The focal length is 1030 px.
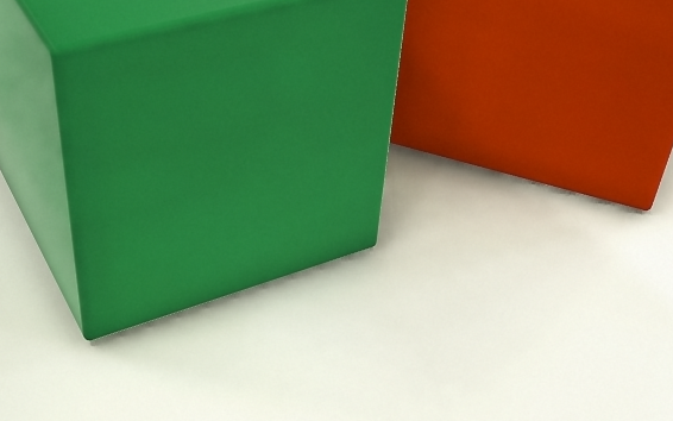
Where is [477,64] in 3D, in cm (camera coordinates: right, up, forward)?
(2.4, 2.5, 17.5)

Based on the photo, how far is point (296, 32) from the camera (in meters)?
0.133

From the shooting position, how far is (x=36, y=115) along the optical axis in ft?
0.442

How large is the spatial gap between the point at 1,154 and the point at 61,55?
0.057 m

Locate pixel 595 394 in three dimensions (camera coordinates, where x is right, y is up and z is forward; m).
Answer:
(0.037, -0.026, 0.149)

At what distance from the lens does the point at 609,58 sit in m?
0.166

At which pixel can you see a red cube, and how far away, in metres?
(593, 58), 0.167 metres

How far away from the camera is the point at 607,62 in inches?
6.56

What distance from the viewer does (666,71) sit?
164 millimetres

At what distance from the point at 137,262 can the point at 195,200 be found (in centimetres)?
1.2

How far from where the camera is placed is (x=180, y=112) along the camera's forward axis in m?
0.131

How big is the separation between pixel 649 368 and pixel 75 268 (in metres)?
0.084

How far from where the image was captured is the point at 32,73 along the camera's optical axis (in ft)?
0.424

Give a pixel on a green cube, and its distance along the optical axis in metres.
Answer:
[161, 152], 0.134 metres

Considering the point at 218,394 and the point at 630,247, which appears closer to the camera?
the point at 218,394

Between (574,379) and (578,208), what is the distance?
4.0 cm

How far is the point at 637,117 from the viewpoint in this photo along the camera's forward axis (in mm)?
171
